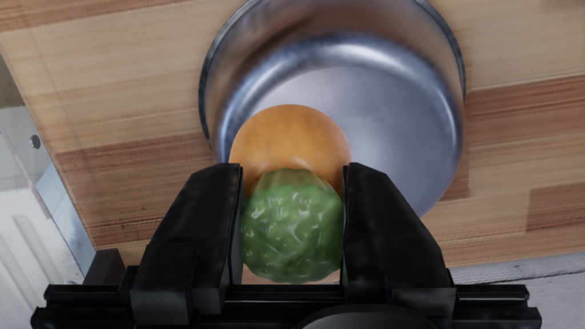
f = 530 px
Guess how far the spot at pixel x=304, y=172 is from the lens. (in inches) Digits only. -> 5.3
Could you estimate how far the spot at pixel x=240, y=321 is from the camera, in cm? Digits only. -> 10.3
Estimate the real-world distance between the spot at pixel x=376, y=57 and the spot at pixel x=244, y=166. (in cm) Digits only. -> 6.7
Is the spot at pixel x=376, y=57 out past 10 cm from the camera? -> yes
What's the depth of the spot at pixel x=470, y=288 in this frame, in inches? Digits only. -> 4.3
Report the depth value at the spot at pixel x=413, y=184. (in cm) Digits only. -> 20.7
